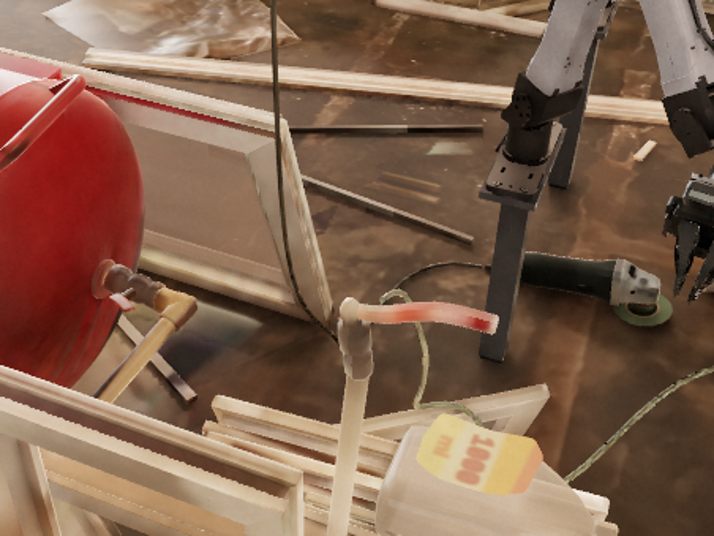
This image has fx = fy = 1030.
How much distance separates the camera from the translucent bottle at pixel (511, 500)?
roughly 0.90 m

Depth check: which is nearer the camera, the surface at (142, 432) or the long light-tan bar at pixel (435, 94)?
the surface at (142, 432)

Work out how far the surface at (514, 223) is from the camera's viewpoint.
roughly 1.60 m

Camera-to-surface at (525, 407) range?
roughly 1.35 m

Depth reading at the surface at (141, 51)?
roughly 2.57 m

